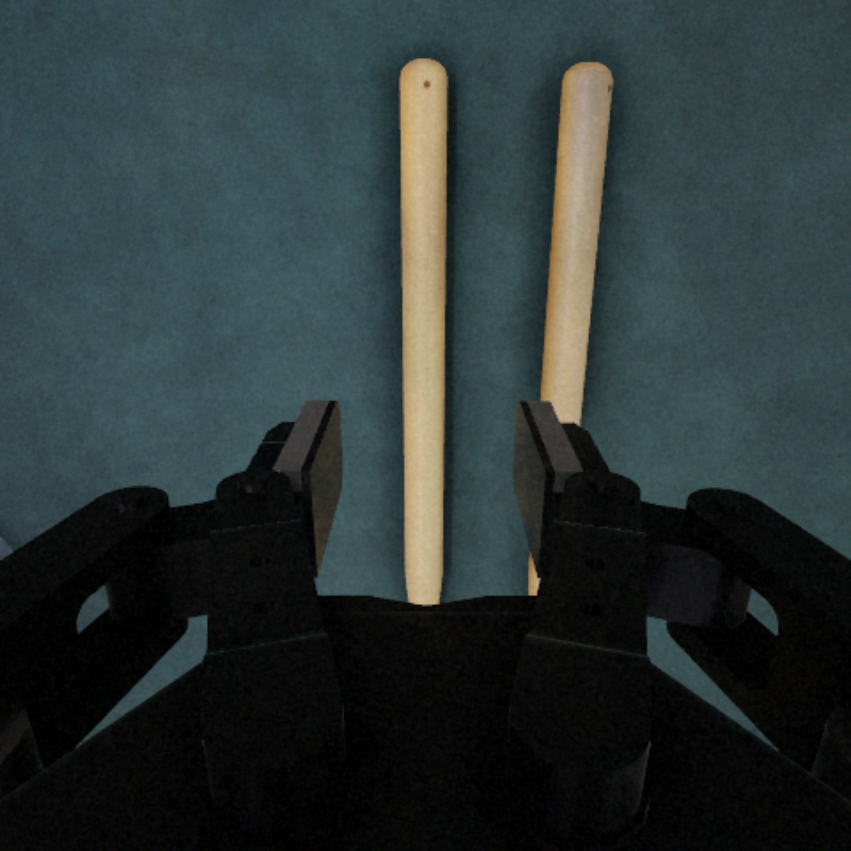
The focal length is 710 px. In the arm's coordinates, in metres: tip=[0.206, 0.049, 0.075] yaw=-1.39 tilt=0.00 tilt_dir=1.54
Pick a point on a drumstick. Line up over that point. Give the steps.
Drumstick: at (584, 139)
Going straight down, the gripper lands at: (429, 329)
Gap right in the picture: about 0.048 m
Gap up in the picture: about 0.061 m
Picture right, in the arm's axes = (cos(yaw), sin(yaw)) = (cos(-1.39), sin(-1.39)) = (0.180, -0.984)
Picture up, in the arm's axes = (-sin(yaw), cos(yaw)) = (0.984, 0.180)
Move = gap right * picture right + gap up * picture up = 0.048 * (0.180, -0.984) + 0.061 * (0.984, 0.180) = (0.069, -0.036) m
Target = tip + move = (0.206, 0.049) + (0.069, -0.036) = (0.275, 0.013) m
Length of the move = sqrt(0.069^2 + (-0.036)^2) = 0.078 m
Lined up before the move (within 0.02 m)? 0.078 >= 0.02, so no
